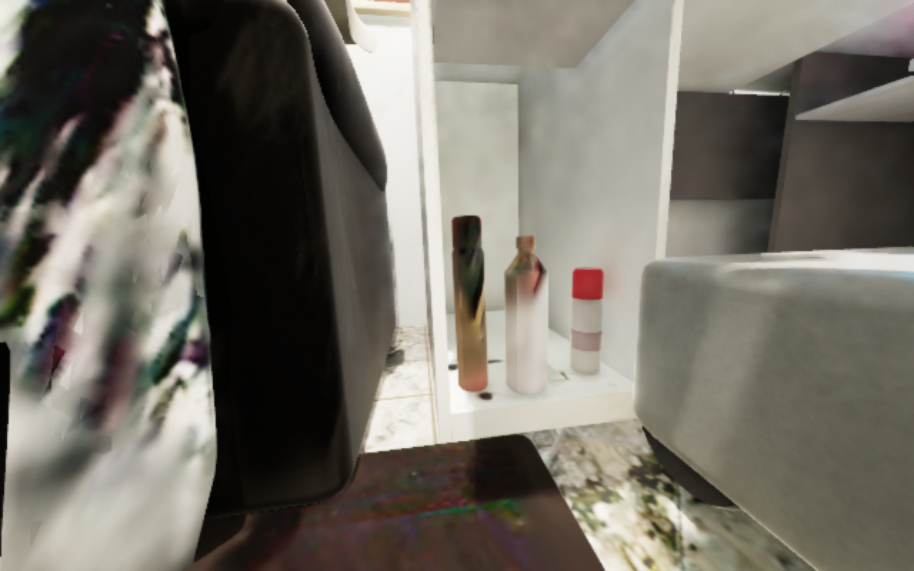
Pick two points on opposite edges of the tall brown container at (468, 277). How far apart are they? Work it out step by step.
True size: about 28.3 cm
Edge pixels: (465, 215), (474, 392)
Apparent size = sqrt((474 - 465)^2 + (392 - 215)^2) = 177 px
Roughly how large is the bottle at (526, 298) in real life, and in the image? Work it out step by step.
True size: about 24.8 cm
Edge pixels: (526, 235), (526, 395)
Apparent size = 395 - 235 = 160 px
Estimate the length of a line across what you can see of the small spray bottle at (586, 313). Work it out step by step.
True size: about 19.2 cm
Edge pixels: (585, 373), (588, 266)
Apparent size = sqrt((588 - 585)^2 + (373 - 266)^2) = 107 px
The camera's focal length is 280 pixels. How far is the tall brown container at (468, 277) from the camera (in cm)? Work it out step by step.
Depth = focal length * true size / apparent size = 280 * 28.3 / 177 = 44.8 cm
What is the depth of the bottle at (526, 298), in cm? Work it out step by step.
Depth = focal length * true size / apparent size = 280 * 24.8 / 160 = 43.4 cm
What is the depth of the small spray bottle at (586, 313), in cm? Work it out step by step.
Depth = focal length * true size / apparent size = 280 * 19.2 / 107 = 50.2 cm
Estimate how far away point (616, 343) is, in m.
0.502
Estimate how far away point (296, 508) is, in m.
0.299
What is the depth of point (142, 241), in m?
0.202
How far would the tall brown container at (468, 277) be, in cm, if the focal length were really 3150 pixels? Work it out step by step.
Depth = focal length * true size / apparent size = 3150 * 28.3 / 177 = 503.6 cm
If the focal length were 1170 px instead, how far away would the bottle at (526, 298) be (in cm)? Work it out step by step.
Depth = focal length * true size / apparent size = 1170 * 24.8 / 160 = 181.3 cm
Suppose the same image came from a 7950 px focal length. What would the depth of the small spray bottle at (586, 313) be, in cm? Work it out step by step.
Depth = focal length * true size / apparent size = 7950 * 19.2 / 107 = 1426.5 cm
